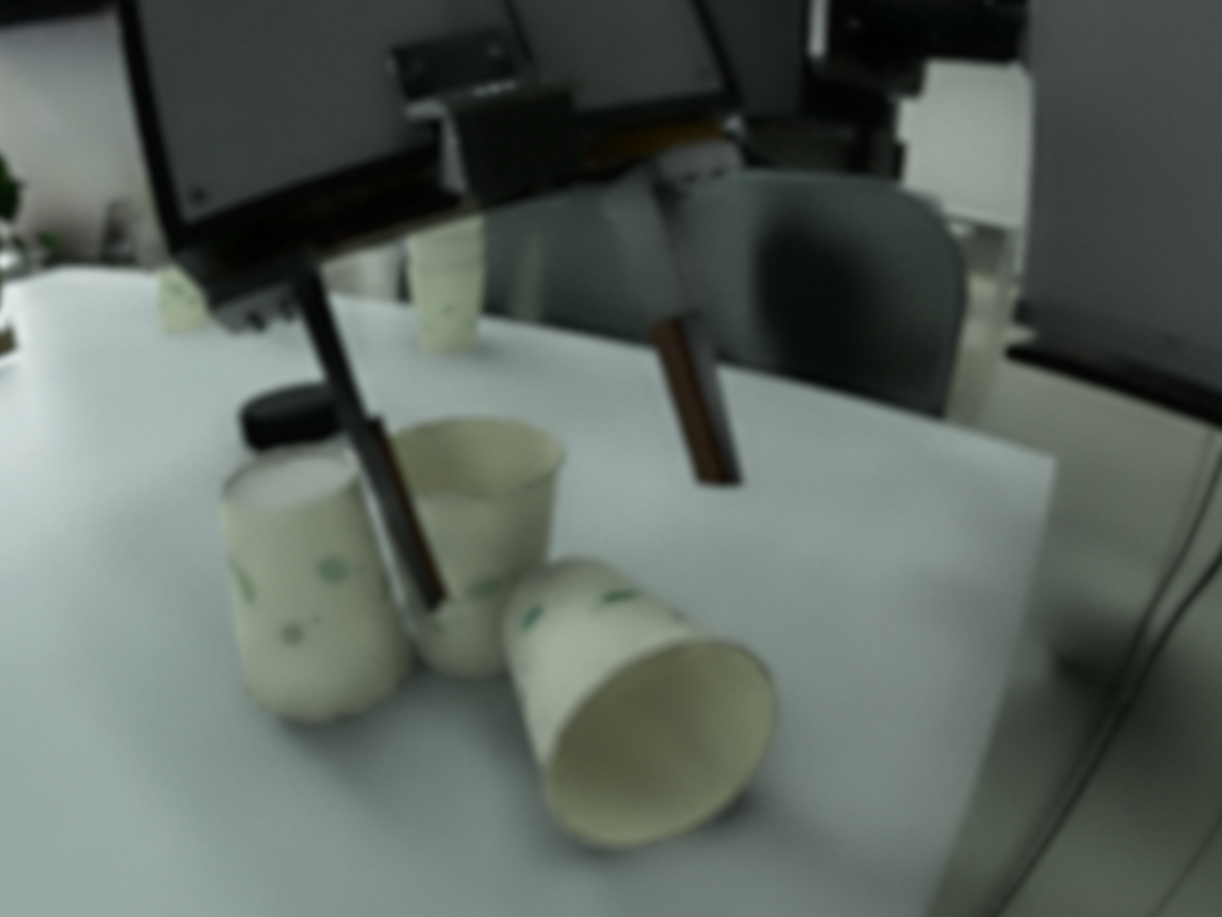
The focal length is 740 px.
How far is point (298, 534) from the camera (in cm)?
22.5
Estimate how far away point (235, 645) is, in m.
0.287
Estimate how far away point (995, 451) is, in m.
0.507
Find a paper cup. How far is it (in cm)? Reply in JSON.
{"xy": [594, 678], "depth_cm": 18.5}
